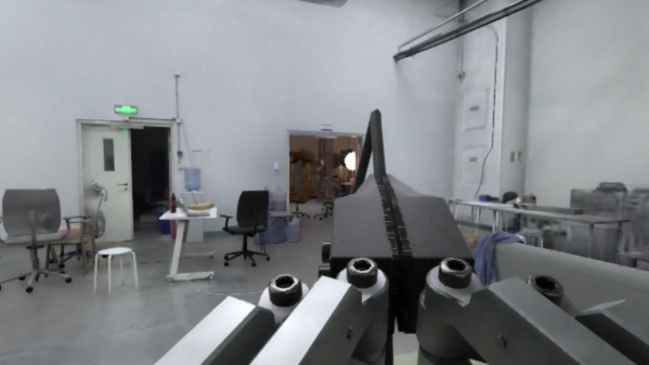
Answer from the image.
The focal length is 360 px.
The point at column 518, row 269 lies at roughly 1.43 meters from the camera.
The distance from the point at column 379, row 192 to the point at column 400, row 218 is 0.02 meters.
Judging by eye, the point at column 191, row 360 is 0.04 meters from the camera.
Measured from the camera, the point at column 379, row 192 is 0.10 meters away.
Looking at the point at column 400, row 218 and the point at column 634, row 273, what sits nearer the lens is the point at column 400, row 218.
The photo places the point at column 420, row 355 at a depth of 0.07 meters.
